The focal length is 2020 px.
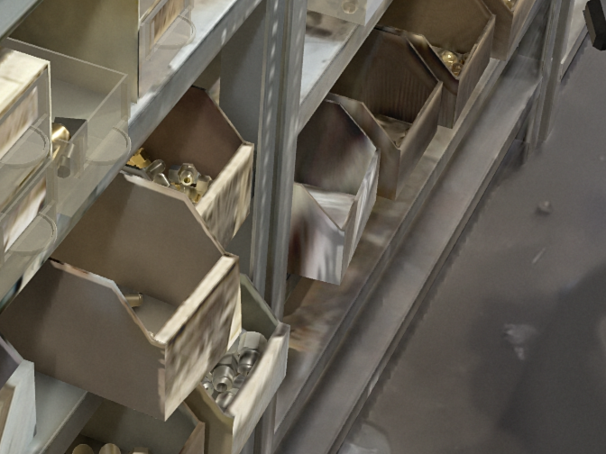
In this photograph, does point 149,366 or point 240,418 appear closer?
point 149,366

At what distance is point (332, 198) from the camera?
1.98 m

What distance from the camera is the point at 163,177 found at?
1.63 metres

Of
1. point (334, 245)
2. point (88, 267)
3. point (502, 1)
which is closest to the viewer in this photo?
point (88, 267)

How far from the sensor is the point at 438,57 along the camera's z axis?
2033 millimetres

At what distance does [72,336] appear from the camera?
57.84 inches

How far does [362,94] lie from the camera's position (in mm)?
2083

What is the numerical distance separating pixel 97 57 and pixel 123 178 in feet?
0.41

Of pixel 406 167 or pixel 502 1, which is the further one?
pixel 502 1

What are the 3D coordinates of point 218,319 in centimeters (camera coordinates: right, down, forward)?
(-6.3, 6.9, 151.0)

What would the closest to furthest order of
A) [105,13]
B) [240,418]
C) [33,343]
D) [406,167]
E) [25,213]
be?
[25,213] < [105,13] < [33,343] < [240,418] < [406,167]

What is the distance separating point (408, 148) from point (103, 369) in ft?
1.93

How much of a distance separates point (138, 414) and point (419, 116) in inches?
18.68

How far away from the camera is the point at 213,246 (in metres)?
1.51

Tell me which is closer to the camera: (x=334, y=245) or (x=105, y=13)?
(x=105, y=13)

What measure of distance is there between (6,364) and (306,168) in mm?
617

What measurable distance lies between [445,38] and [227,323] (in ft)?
2.40

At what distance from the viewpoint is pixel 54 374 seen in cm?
150.4

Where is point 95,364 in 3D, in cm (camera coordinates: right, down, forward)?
(-15.2, 10.1, 147.7)

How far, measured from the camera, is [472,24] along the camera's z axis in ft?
7.05

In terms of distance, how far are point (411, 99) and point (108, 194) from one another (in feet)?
1.98

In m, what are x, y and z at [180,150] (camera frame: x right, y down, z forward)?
(-0.100, -0.062, 1.649)

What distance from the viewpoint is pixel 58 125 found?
1.34 metres
